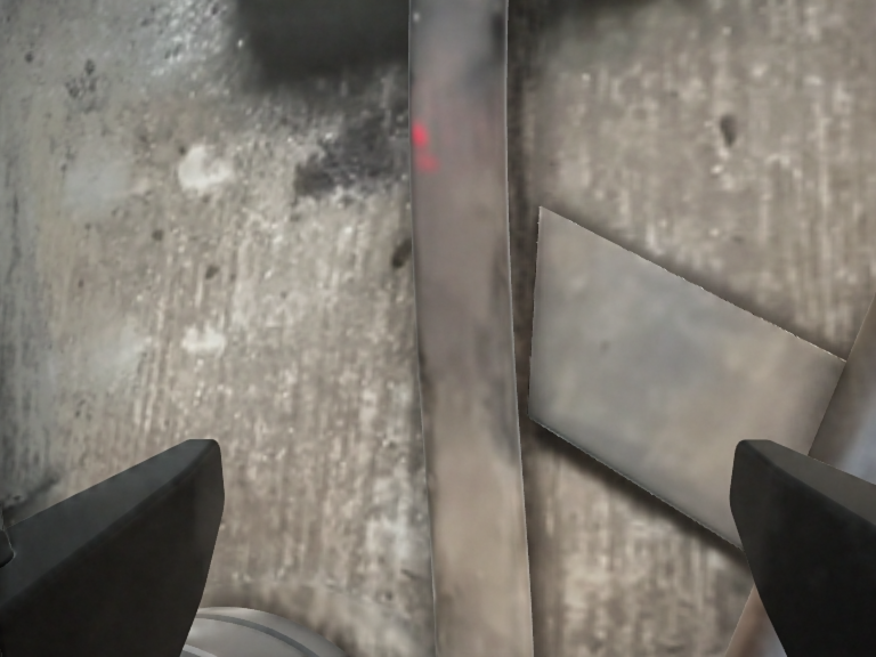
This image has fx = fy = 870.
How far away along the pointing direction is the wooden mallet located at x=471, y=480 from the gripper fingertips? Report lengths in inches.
6.3
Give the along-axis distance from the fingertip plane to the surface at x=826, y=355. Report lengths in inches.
6.3
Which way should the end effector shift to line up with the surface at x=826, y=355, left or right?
right
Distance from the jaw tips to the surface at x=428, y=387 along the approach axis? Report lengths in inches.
6.9
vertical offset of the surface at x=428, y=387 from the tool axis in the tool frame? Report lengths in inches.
2.4 down
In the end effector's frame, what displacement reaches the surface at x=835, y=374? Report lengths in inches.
4.9 to the right; 1.9 down; 6.1 forward
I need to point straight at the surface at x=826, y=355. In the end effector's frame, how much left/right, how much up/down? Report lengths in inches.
4.8 to the right; 1.7 down
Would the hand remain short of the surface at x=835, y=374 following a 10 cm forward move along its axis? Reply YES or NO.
YES
